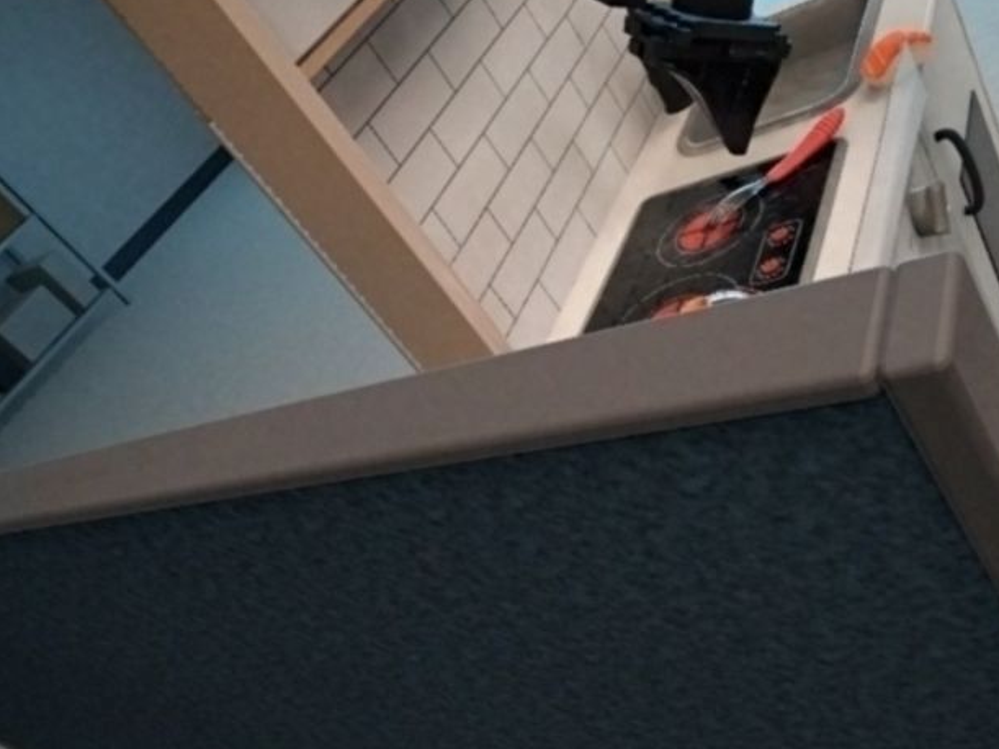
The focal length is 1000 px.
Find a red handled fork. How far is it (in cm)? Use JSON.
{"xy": [823, 128], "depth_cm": 77.9}
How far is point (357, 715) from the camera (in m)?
0.580
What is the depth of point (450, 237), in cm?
73.4
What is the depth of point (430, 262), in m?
0.608
